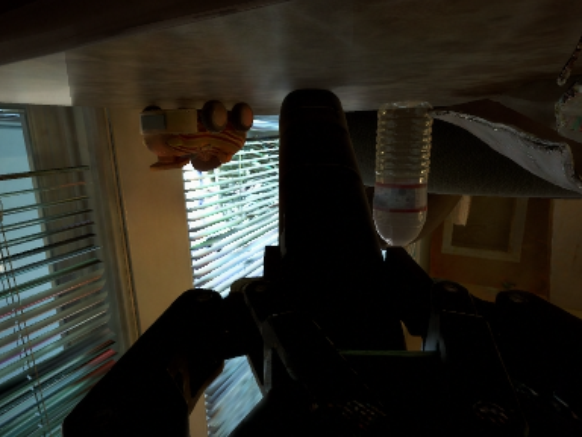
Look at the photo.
Q: What's the depth to the orange toy car @ (199, 135)?
A: Around 13.5 inches.
Q: checking depth order, the point at (38, 395) or the point at (316, 141) nearer the camera?
A: The point at (316, 141), I think.
Q: Quick one: depth of the clear water bottle @ (411, 120)?
A: About 16.7 inches.
